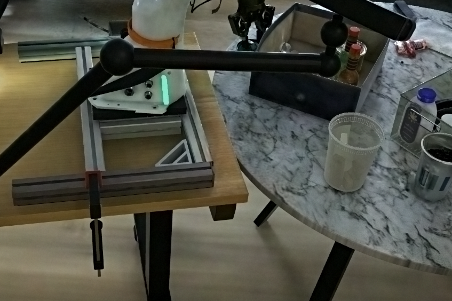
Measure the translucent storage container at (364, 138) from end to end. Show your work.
Real span ~ 16.8 cm
Opposite edges: (330, 185), (365, 114)
Span in pixels = sqrt((365 - 330)**2 + (185 - 114)**2) = 79 px
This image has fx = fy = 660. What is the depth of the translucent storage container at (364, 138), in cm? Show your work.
Distance from the camera = focal length * real span / span in pixels = 660 * 16.8 / 79 = 140.4 cm
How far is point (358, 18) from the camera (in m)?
0.831
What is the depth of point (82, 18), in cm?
334.0
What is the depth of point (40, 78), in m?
1.597
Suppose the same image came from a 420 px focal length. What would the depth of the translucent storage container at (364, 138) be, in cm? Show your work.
Distance from the camera = focal length * real span / span in pixels = 420 * 16.8 / 79 = 89.3 cm
